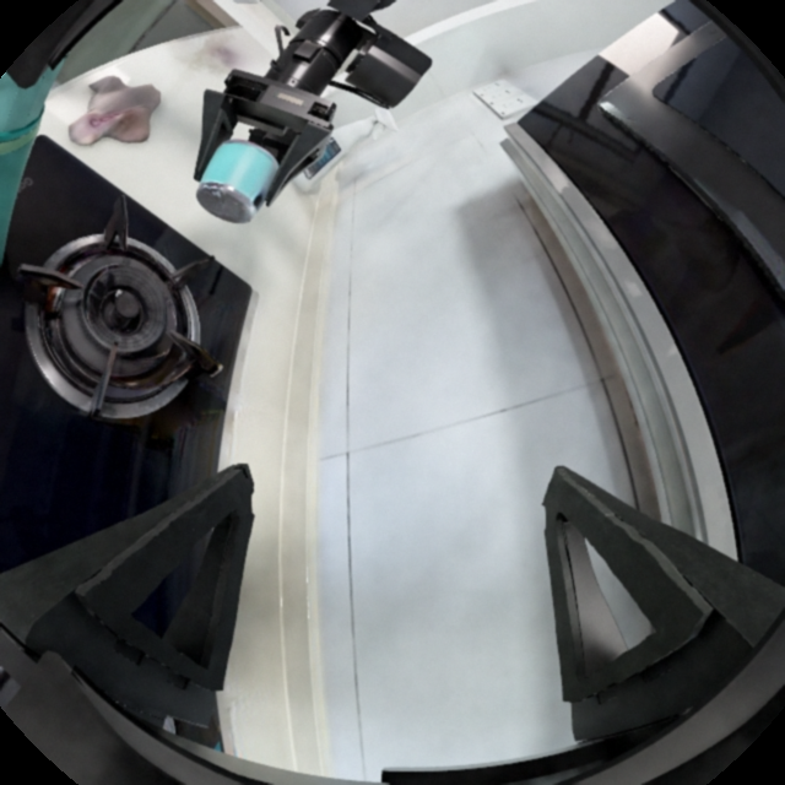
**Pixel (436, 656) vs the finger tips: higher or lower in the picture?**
In the picture, pixel (436, 656) appears lower than the finger tips.

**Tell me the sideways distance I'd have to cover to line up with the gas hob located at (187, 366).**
Maybe 219 millimetres to the left.

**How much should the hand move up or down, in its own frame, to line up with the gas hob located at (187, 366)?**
It's 65 millimetres down.

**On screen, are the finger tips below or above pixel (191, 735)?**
The finger tips appear above pixel (191, 735) in the picture.

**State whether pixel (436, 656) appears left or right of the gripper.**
I'm going with right.

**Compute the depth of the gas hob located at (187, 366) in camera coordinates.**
311 millimetres from the camera.

